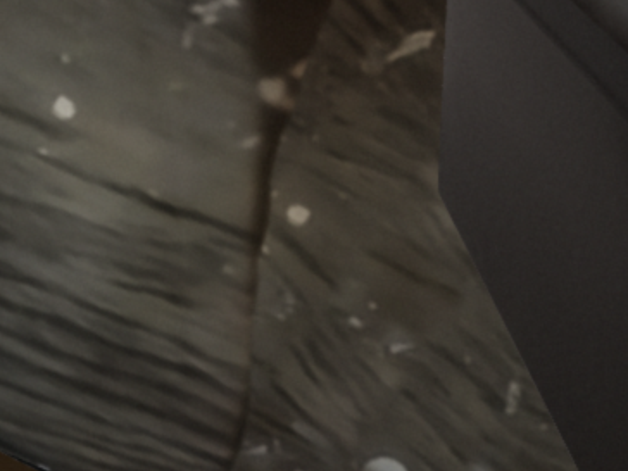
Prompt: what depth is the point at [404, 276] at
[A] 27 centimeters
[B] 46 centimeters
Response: [A] 27 centimeters

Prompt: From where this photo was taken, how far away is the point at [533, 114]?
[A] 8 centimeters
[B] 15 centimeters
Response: [A] 8 centimeters

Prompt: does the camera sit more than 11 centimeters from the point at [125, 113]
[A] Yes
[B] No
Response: [A] Yes

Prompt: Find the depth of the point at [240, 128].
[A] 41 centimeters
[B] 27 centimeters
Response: [B] 27 centimeters

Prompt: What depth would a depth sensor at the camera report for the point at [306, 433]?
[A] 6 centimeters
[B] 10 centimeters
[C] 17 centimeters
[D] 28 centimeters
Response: [D] 28 centimeters

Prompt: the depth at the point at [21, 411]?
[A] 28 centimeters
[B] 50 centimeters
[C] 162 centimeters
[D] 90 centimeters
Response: [A] 28 centimeters

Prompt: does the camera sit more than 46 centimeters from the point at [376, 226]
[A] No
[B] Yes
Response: [A] No

